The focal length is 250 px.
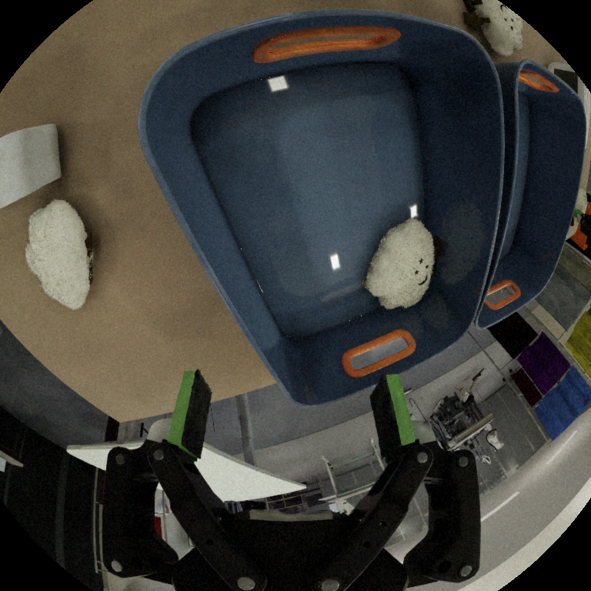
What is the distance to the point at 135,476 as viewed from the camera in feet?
0.223

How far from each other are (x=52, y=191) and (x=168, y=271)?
0.141 m

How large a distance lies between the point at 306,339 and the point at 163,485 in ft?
0.753

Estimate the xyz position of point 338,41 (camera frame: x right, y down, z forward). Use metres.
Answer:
(0.024, -0.142, 0.084)

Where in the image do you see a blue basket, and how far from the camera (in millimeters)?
(375, 136), 160 millimeters

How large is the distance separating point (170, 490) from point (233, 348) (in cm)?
22.4

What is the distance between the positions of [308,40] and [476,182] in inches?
6.54

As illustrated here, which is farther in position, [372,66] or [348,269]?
[348,269]

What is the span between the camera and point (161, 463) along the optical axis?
0.068m

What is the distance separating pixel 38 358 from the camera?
21.7 cm

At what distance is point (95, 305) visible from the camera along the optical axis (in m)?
0.202

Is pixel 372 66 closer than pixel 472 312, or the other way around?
pixel 372 66

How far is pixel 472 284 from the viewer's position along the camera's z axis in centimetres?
18.8

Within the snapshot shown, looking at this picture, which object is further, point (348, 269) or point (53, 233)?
point (348, 269)

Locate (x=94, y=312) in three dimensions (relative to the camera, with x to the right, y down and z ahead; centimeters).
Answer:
(-21.9, 1.8, 20.6)

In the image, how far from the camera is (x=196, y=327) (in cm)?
25.1

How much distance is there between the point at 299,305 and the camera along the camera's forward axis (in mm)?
250

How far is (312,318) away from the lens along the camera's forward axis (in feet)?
0.868
